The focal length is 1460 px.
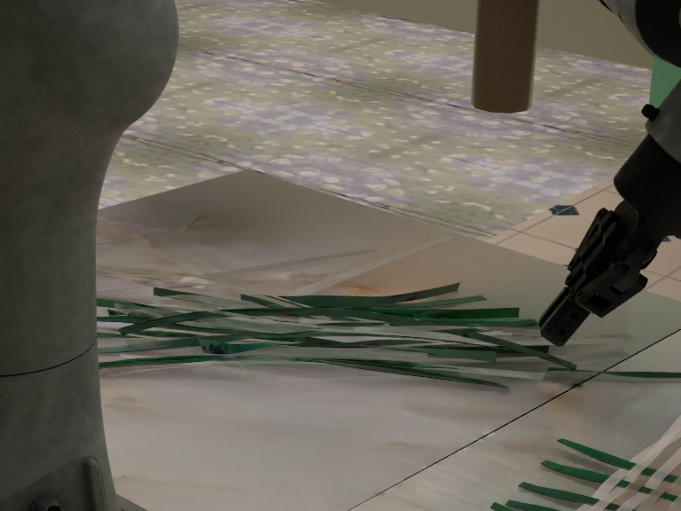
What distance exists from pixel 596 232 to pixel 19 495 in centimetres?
51.6

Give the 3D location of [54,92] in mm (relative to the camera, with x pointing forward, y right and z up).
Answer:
(700, -137, 78)

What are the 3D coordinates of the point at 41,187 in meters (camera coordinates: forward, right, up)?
(0.761, -0.156, 0.035)

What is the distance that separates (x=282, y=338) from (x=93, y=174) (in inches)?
17.82

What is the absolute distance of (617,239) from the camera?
1.096m

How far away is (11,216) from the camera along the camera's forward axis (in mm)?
769

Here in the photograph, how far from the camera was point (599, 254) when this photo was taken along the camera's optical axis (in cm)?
110.1

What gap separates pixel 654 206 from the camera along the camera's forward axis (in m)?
1.067

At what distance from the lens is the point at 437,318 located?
50.60 inches

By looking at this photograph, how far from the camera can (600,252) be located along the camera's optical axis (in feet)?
3.611

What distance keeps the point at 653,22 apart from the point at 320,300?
419 mm

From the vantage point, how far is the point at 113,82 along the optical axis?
0.707 meters

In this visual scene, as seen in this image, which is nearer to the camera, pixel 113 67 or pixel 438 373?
pixel 113 67

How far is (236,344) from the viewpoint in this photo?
1.181 m

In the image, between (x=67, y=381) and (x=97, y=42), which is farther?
(x=67, y=381)

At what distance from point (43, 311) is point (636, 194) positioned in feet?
1.549

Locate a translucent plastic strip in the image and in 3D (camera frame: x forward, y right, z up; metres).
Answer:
(420,327), at (1.166, 0.064, -0.058)

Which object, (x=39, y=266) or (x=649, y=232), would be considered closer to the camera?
(x=39, y=266)

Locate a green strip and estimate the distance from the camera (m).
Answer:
(462, 354), 1.186 m
